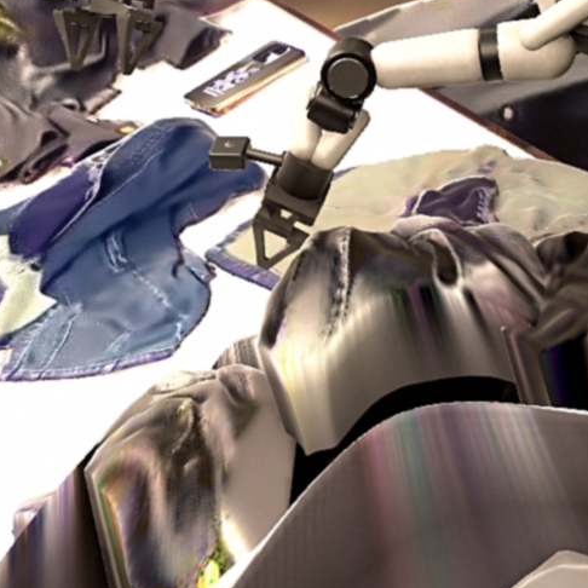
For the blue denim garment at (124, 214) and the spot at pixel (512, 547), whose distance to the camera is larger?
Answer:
blue denim garment at (124, 214)
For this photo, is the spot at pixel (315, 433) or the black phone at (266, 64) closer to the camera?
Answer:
spot at pixel (315, 433)
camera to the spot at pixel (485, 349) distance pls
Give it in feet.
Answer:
13
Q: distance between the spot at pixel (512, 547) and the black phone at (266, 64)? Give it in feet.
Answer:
5
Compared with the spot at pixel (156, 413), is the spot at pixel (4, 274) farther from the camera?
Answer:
Yes.
